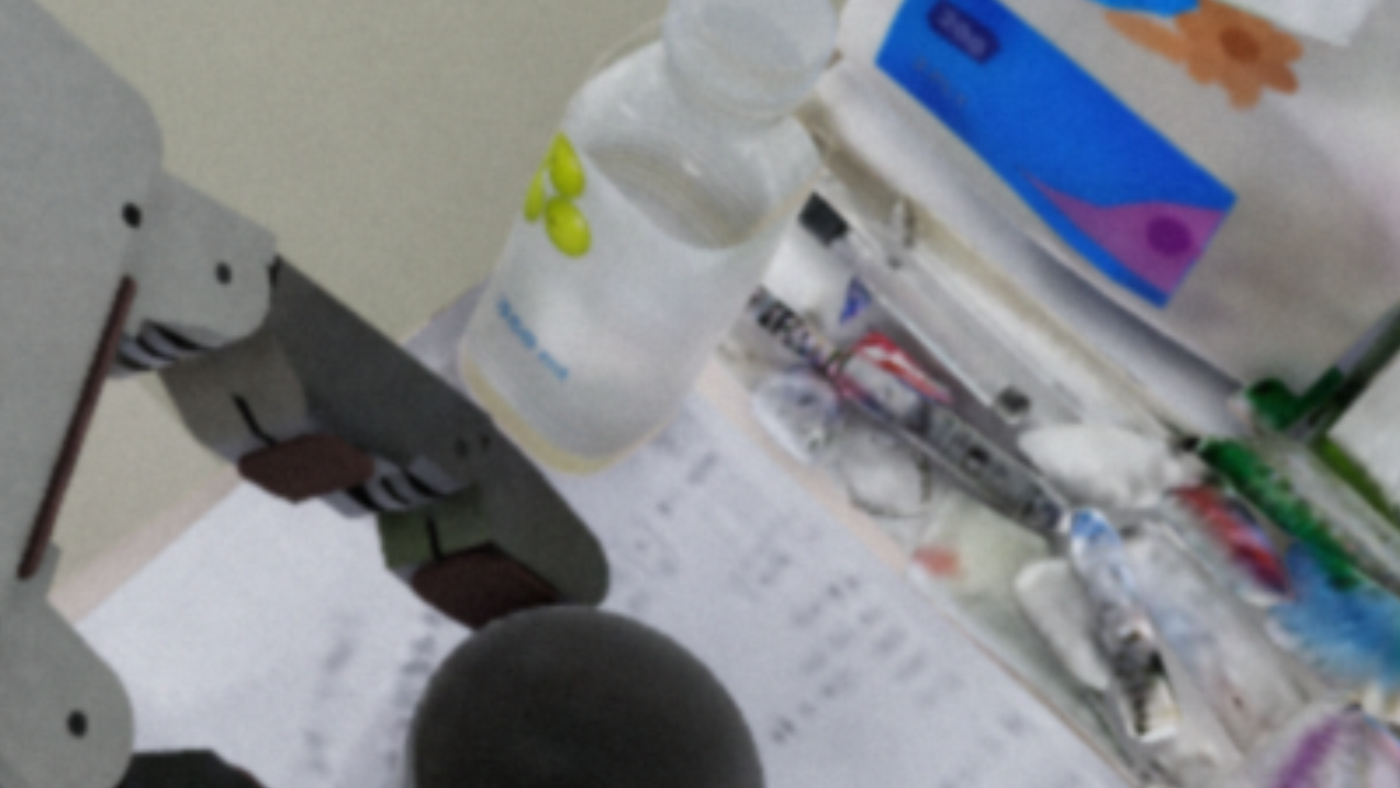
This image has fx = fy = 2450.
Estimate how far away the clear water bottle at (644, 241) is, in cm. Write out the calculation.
True span ≈ 6.9 cm
Edges: (535, 173), (745, 304)
Span in pixels = √((745 − 535)² + (304 − 173)²) = 248 px
Distance from the camera = focal length × true span ÷ span in pixels = 2450 × 6.9 ÷ 248 = 68.2 cm
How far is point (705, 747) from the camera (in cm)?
58.5
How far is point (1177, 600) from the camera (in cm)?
75.6
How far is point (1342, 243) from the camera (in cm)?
73.5
